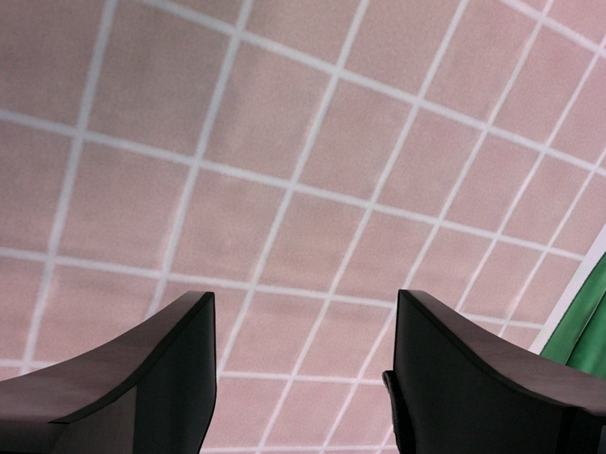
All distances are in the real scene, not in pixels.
> How far is it from pixel [342, 255] over to pixel [593, 259]?
Approx. 164 millimetres
> Give the 3D distance separating pixel [131, 38] and pixel [118, 124].
Approx. 28 millimetres
> Which is closest to the camera between pixel [436, 259] and pixel [396, 145]?
Pixel [396, 145]
> Length of the straight line joining pixel [472, 269] and pixel [436, 259]?
Approx. 25 millimetres
> does the camera sit more than 100 millimetres from pixel [342, 255]
Yes or no?
Yes
> Which is the more distant of pixel [131, 38] and pixel [472, 269]?
Pixel [472, 269]
